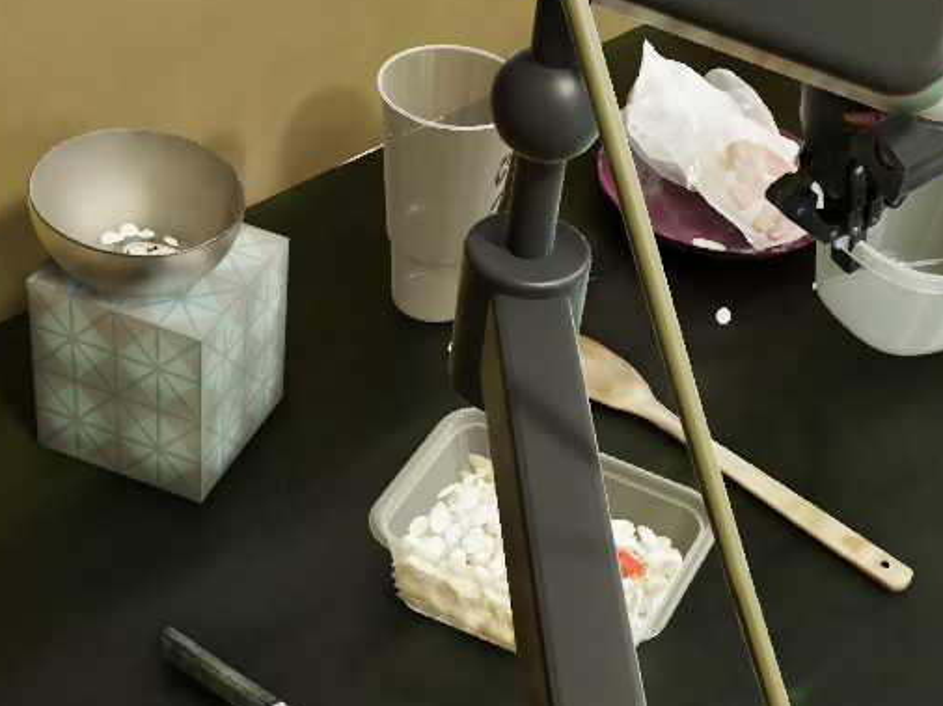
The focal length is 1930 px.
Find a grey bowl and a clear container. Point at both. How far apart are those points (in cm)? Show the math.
Grey bowl: pixel (136, 187), depth ≈ 116.3 cm
Clear container: pixel (444, 470), depth ≈ 116.7 cm
Gap in the image plane ≈ 25.1 cm
Depth gap = 116.7 − 116.3 = 0.4 cm
Straight-line distance = √(gap in the image plane² + depth gap²) = √(25.1² + 0.4²) = 25.1 cm
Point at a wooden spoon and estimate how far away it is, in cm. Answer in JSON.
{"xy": [766, 492], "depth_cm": 124.2}
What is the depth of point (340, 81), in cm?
141.0
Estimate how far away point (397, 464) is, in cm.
123.1
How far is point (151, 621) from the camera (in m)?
1.111
